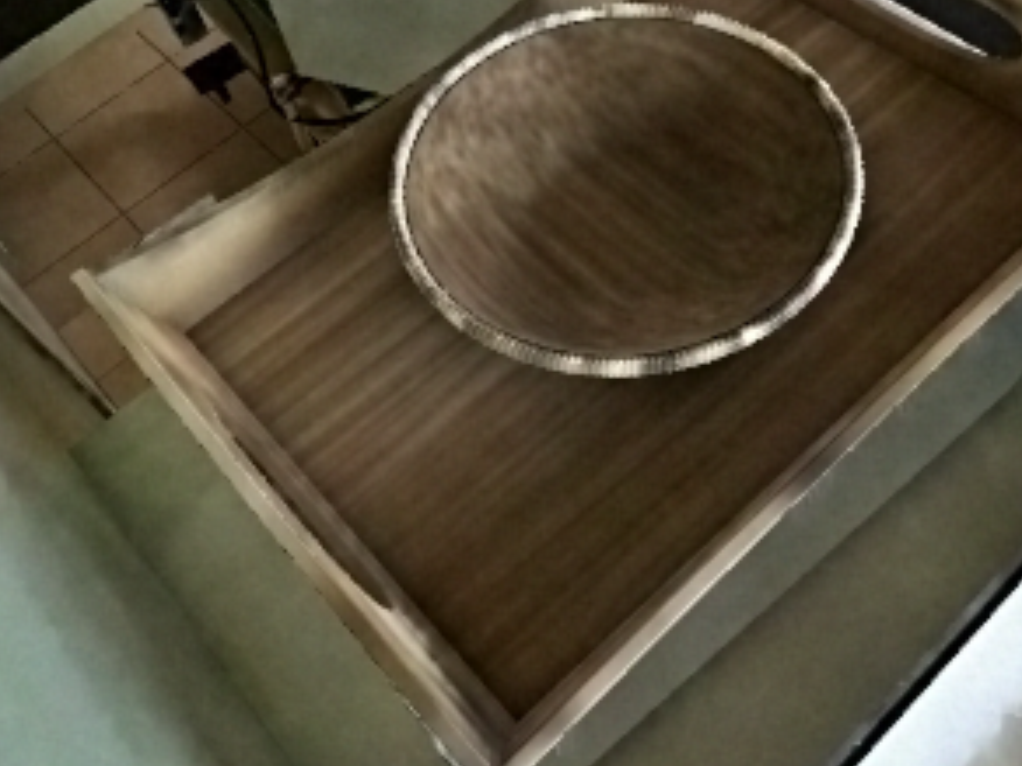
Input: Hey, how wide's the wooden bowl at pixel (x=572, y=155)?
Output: Around 24.7 centimeters
